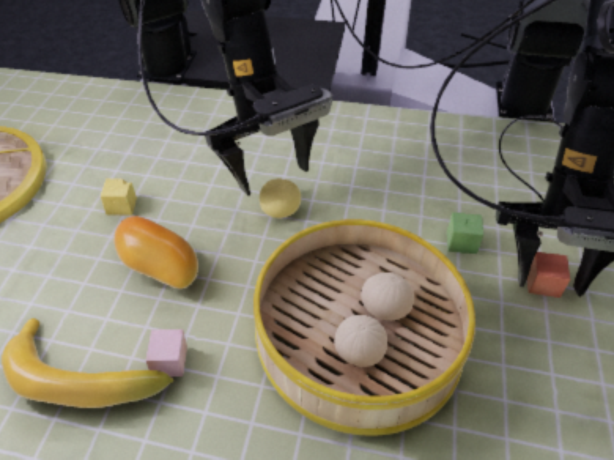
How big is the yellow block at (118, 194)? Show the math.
Actual span ≈ 4.9 cm
Edge pixels: (118, 178), (118, 215)
Span in the image = 215 − 178 = 37 px
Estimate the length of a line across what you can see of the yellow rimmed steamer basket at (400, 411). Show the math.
Actual span ≈ 21.1 cm
Edge pixels: (255, 326), (475, 326)
Span in the image = 475 − 255 = 220 px
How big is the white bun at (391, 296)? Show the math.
Actual span ≈ 5.2 cm
Edge pixels: (362, 296), (414, 296)
Span in the image = 414 − 362 = 52 px
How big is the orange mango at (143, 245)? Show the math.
Actual span ≈ 10.9 cm
Edge pixels: (115, 231), (196, 272)
Span in the image = √((196 − 115)² + (272 − 231)²) = 91 px
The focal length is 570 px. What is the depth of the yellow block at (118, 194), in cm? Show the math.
Depth = focal length × actual span / span in the image = 570 × 4.9 / 37 = 75.5 cm
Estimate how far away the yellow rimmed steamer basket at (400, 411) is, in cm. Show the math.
Depth = focal length × actual span / span in the image = 570 × 21.1 / 220 = 54.7 cm
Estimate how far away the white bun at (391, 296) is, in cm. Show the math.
Depth = focal length × actual span / span in the image = 570 × 5.2 / 52 = 57.0 cm
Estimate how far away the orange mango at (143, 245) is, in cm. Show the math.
Depth = focal length × actual span / span in the image = 570 × 10.9 / 91 = 68.3 cm
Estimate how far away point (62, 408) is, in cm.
56.4
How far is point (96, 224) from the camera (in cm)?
73.7
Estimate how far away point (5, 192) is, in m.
0.754
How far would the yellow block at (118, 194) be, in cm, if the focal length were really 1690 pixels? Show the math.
Depth = focal length × actual span / span in the image = 1690 × 4.9 / 37 = 223.8 cm
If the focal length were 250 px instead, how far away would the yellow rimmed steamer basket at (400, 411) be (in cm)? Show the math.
Depth = focal length × actual span / span in the image = 250 × 21.1 / 220 = 24.0 cm
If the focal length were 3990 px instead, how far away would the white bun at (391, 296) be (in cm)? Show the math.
Depth = focal length × actual span / span in the image = 3990 × 5.2 / 52 = 399.0 cm
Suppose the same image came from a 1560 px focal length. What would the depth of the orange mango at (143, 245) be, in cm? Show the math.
Depth = focal length × actual span / span in the image = 1560 × 10.9 / 91 = 186.9 cm
